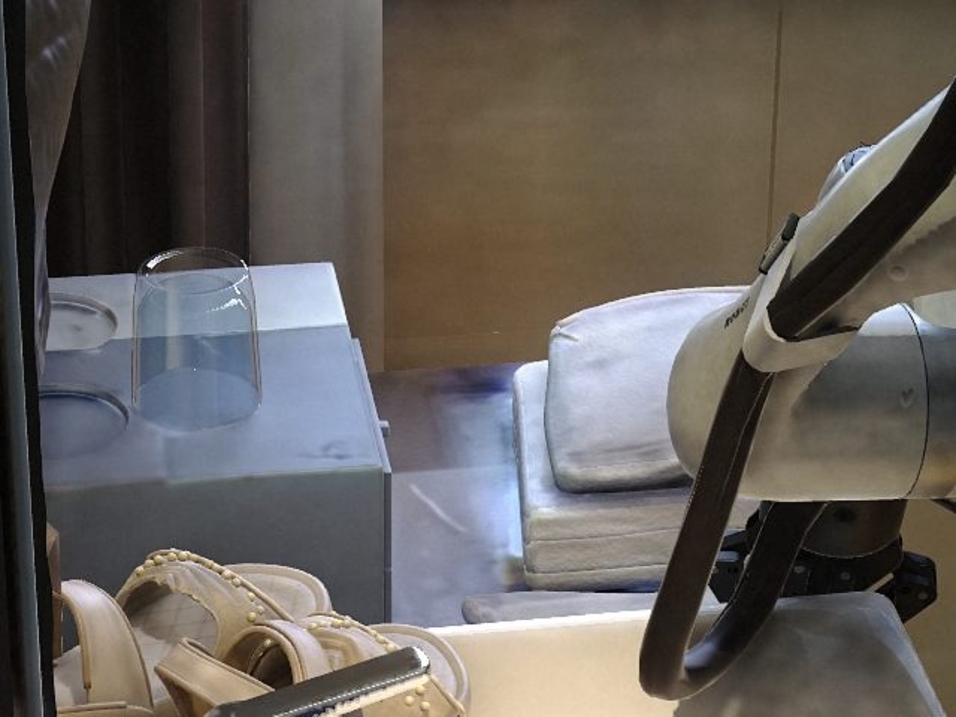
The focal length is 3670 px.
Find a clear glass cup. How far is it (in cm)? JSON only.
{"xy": [171, 296], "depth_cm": 200.8}
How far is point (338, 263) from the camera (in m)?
2.501
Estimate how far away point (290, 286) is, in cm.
219.8
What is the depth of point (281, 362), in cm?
211.4
